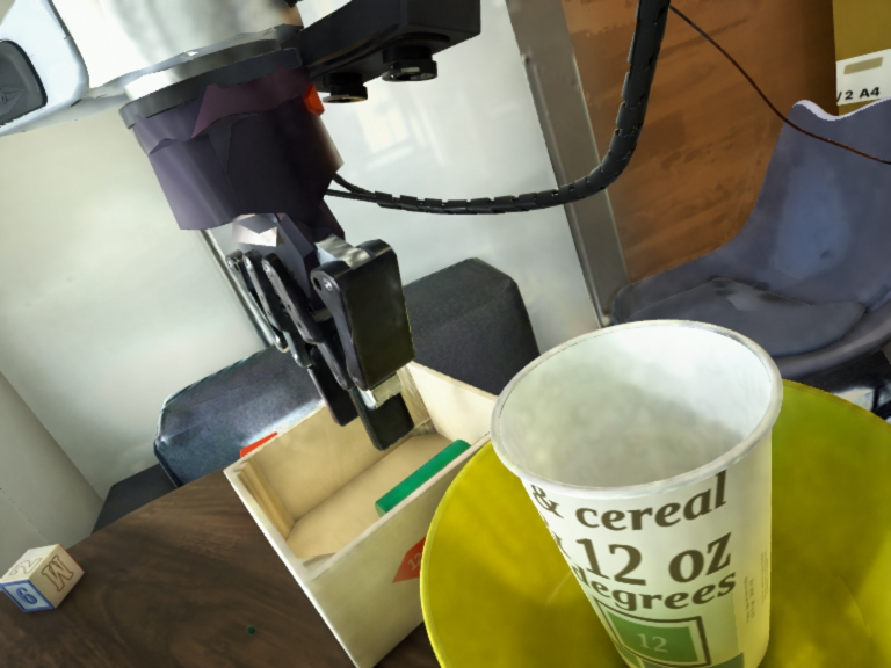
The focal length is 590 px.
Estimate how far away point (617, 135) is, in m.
0.257
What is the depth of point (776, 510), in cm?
25.1
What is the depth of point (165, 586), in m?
0.376
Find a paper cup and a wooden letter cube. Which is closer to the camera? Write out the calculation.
Paper cup: at (690, 578), depth ≈ 17.3 cm
Wooden letter cube: at (43, 576), depth ≈ 39.2 cm
Depths: 17.3 < 39.2
Answer: paper cup
